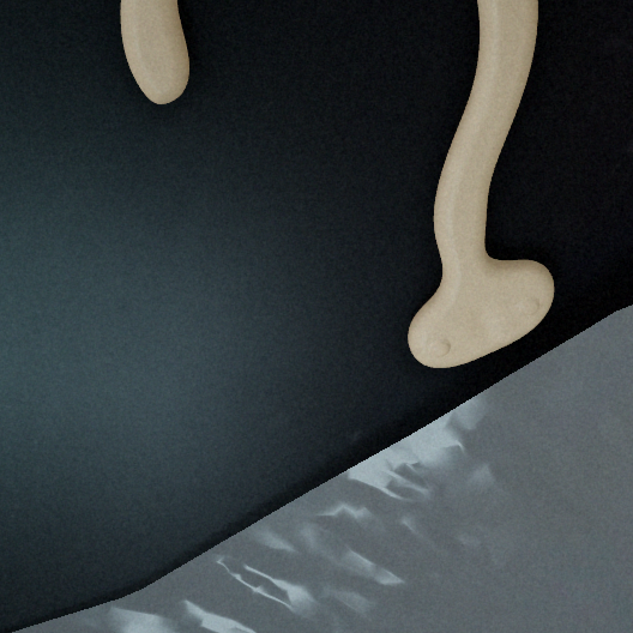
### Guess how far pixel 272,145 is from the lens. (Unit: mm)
145 millimetres

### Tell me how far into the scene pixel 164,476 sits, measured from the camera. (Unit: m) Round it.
0.17 metres

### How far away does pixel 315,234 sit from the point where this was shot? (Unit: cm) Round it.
15 centimetres

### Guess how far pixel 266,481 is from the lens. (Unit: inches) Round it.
7 inches

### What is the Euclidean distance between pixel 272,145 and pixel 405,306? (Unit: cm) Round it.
3 centimetres

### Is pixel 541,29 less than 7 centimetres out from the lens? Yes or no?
No

